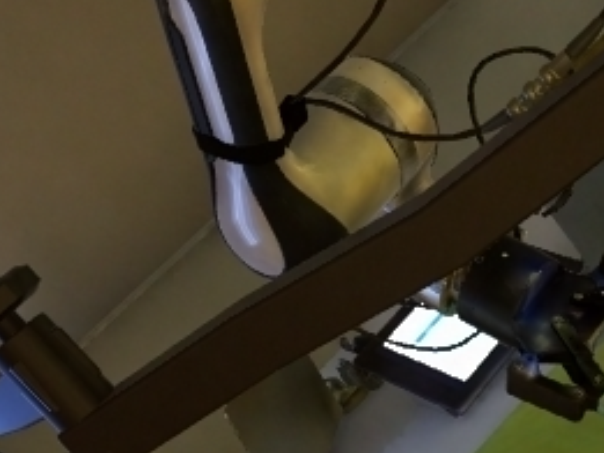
A string stretched from the point at (549, 308) to the point at (297, 380) would measure 93.6 centimeters.
From the look of it, the point at (558, 336) is 80.3 centimeters from the camera.
Of the point at (297, 380) and the point at (207, 357), the camera is closer to the point at (207, 357).
Measured from the camera, the farther of the point at (570, 431) and the point at (221, 77) is the point at (570, 431).
In this image, the depth of the point at (549, 308) is roughly 82.4 centimeters.
The distance from the camera to the point at (116, 431) is 36.7 centimeters.
